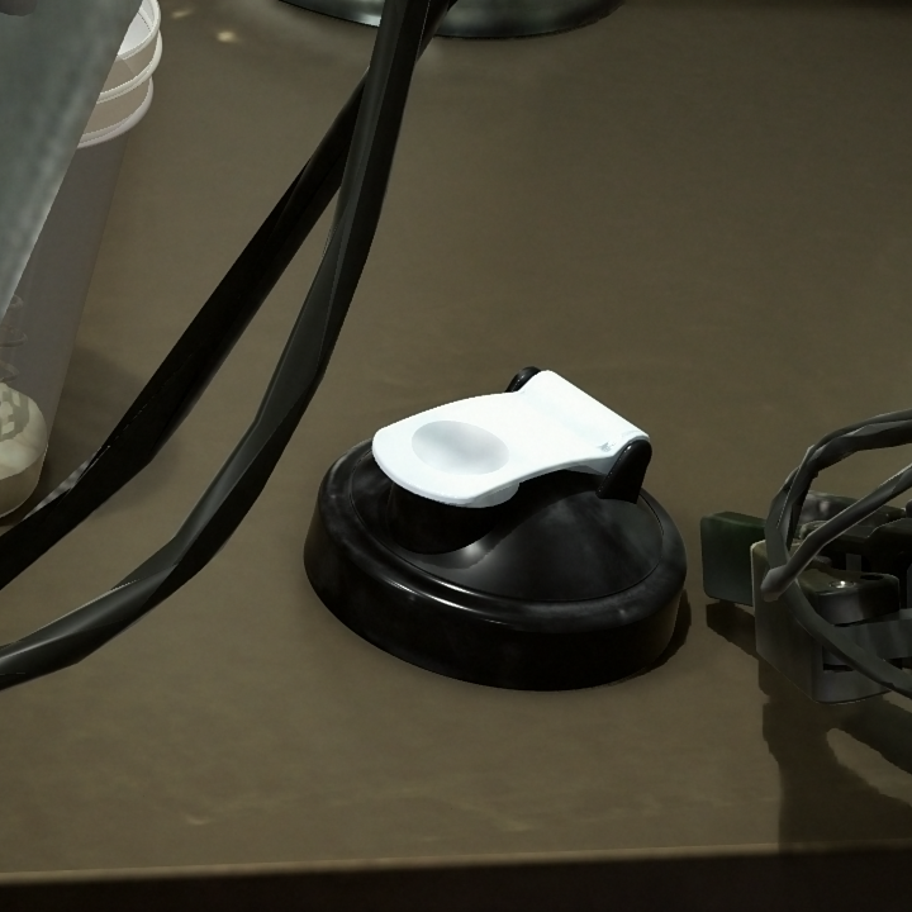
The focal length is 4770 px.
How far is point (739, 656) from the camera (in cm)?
120.9
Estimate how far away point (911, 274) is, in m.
1.417
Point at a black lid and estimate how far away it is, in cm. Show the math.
Pixel: (473, 490)
Opposite edges: (341, 621), (647, 492)
Size in pixels = sqrt((647 - 341)^2 + (621 - 492)^2) = 332 px
True size: about 8.6 cm
Depth = focal length * true size / size in pixels = 4770 * 8.6 / 332 = 123.6 cm
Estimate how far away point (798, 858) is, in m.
1.143
